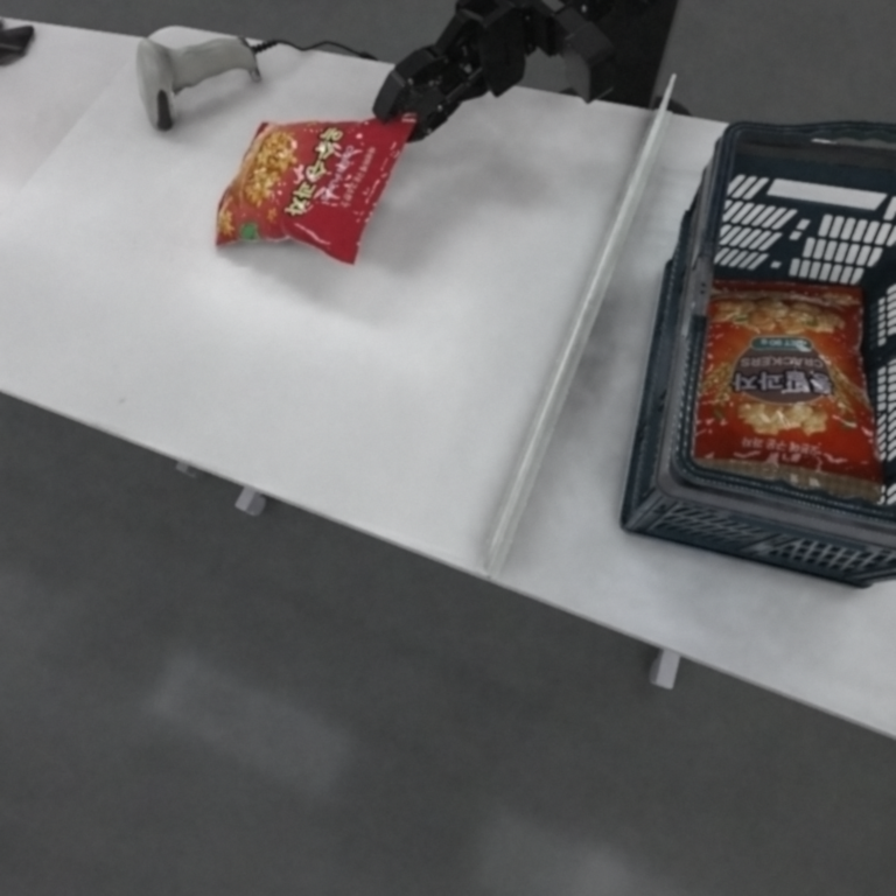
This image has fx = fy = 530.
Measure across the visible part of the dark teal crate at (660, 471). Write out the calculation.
Actual size ~ 34.7 cm
Opposite edges: (757, 121), (757, 566)
Size in the image = 566 - 121 = 445 px
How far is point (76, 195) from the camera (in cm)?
69.6
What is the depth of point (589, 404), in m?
0.522
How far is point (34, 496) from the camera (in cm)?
139.5
